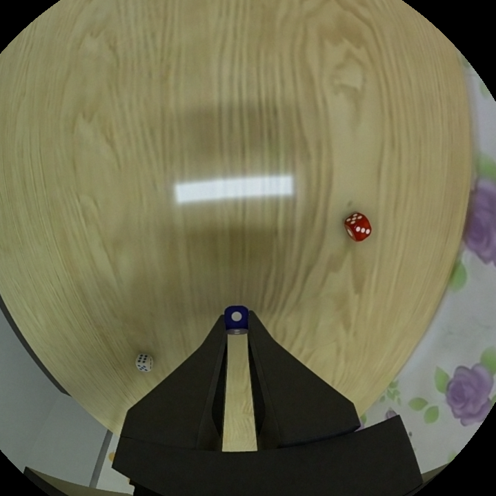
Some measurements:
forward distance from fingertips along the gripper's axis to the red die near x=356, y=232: 0.03 m.
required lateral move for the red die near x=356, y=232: Right.
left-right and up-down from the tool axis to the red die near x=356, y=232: 0.08 m right, 0.04 m up.
